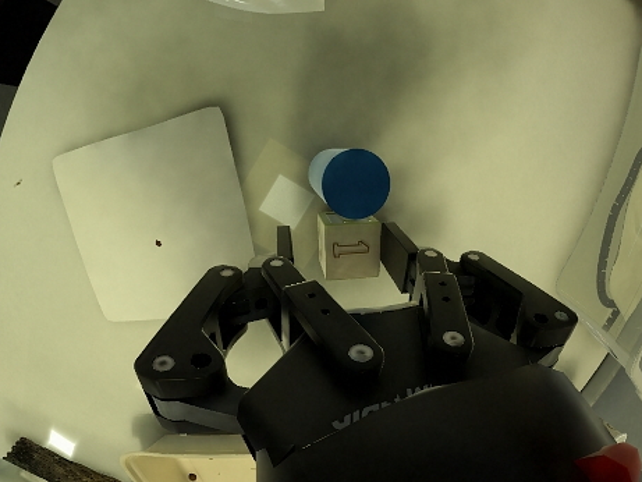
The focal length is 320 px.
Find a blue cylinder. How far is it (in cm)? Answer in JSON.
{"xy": [336, 180], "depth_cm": 12.6}
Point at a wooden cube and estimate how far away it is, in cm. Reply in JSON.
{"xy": [337, 250], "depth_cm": 16.1}
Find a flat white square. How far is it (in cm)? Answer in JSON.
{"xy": [170, 229], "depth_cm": 19.0}
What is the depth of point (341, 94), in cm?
17.6
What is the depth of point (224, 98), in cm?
17.8
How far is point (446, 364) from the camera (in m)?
0.067
